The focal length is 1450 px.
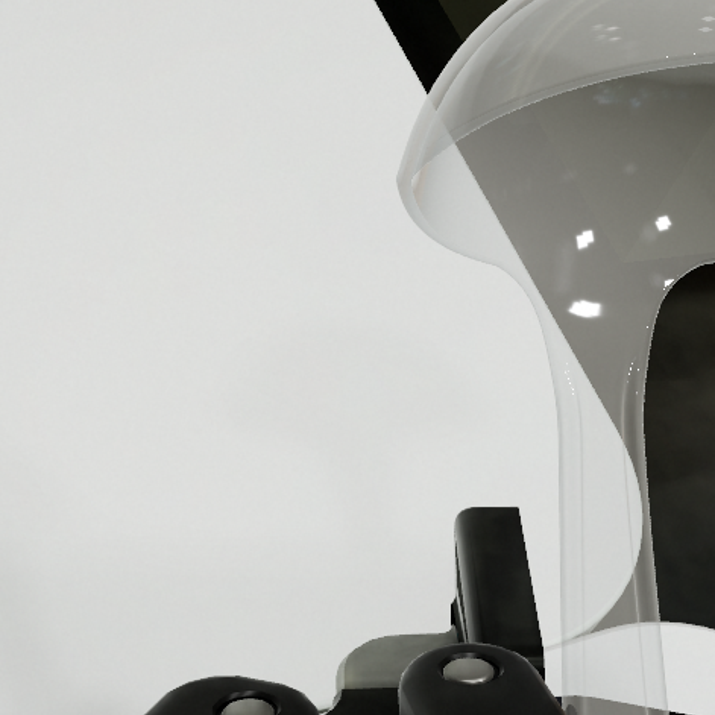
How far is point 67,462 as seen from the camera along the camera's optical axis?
0.311 metres

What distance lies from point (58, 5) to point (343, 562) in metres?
0.183

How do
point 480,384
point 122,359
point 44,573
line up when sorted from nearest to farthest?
point 44,573 < point 122,359 < point 480,384

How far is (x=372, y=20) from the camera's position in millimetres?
441

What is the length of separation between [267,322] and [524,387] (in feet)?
0.220

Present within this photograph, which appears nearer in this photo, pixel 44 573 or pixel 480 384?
pixel 44 573

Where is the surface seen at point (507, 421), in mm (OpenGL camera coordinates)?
(37, -16, -356)

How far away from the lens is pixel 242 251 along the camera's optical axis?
1.198 ft

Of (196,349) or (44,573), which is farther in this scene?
(196,349)

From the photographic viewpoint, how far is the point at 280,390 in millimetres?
341

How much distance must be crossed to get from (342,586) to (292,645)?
0.063 feet

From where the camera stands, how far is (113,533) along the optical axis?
30.3 centimetres

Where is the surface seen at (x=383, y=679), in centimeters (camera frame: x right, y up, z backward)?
(0.2, -2.9, -13.1)

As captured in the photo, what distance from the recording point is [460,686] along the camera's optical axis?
0.117 metres

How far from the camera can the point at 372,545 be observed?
321 millimetres

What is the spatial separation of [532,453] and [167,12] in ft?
0.545

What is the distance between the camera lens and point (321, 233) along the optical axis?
37.8 cm
